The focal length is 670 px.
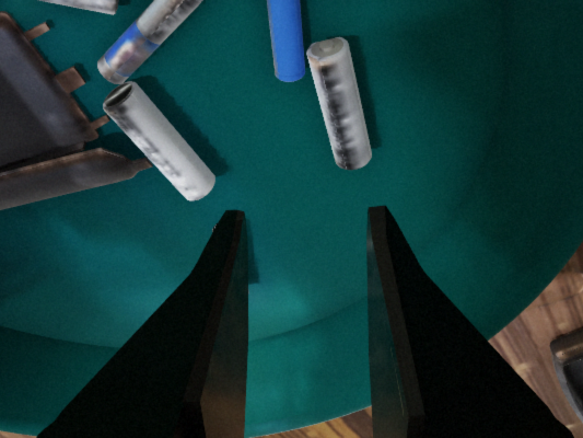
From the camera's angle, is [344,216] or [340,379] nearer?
[344,216]

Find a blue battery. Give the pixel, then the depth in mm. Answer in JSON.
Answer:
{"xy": [290, 70], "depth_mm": 219}

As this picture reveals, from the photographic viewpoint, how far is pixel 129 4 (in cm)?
21.0

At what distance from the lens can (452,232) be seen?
28.6cm

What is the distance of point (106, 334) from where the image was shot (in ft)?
1.110

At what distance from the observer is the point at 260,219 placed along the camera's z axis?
0.282m

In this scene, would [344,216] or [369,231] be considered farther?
[344,216]

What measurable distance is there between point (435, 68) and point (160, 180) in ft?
0.372

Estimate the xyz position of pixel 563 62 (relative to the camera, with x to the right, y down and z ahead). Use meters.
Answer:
(0.085, -0.049, 0.206)

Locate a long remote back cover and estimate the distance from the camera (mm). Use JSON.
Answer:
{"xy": [86, 173], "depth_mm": 247}

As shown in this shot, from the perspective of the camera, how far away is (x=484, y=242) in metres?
0.273

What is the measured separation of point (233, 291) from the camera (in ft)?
0.466

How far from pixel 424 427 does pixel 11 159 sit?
7.76 inches

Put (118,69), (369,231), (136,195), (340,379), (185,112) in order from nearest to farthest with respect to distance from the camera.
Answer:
(369,231) → (118,69) → (185,112) → (136,195) → (340,379)

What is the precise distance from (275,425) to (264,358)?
1.32 inches

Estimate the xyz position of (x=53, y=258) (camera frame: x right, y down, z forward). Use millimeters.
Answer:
(-104, 17, 296)

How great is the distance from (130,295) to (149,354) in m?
0.204

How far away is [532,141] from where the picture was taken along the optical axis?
0.237 m

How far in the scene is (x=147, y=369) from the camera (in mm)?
116
